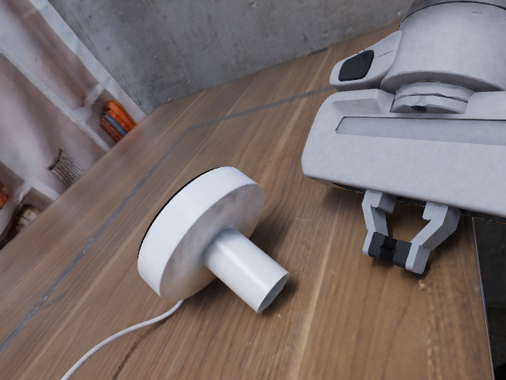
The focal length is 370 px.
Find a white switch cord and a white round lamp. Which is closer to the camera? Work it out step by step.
White switch cord: at (179, 303), depth ≈ 33.9 cm
White round lamp: at (205, 245), depth ≈ 28.7 cm
Compare the depths: 28.7 < 33.9
Closer: white round lamp
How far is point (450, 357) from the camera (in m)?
0.210
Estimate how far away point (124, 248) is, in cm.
47.6
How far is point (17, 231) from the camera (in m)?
0.716
